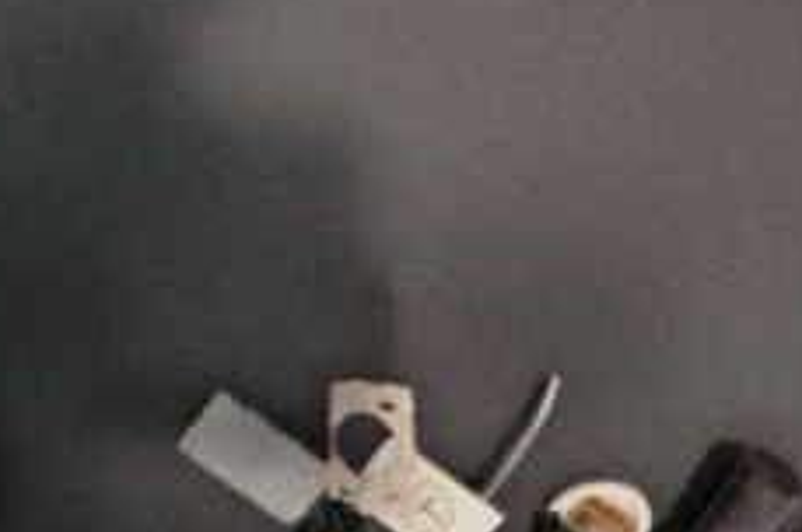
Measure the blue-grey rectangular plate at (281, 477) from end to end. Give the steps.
Actual span ≈ 2.9 cm
Edges: (198, 416), (314, 498)
Apparent span = √((314 − 198)² + (498 − 416)²) = 142 px
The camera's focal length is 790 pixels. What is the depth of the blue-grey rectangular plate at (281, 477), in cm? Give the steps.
Depth = focal length × actual span / apparent span = 790 × 2.9 / 142 = 16.1 cm
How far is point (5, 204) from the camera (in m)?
0.140
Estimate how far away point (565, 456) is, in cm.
15.3
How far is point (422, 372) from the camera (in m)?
0.148
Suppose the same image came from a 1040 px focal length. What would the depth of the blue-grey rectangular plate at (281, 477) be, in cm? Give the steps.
Depth = focal length × actual span / apparent span = 1040 × 2.9 / 142 = 21.2 cm
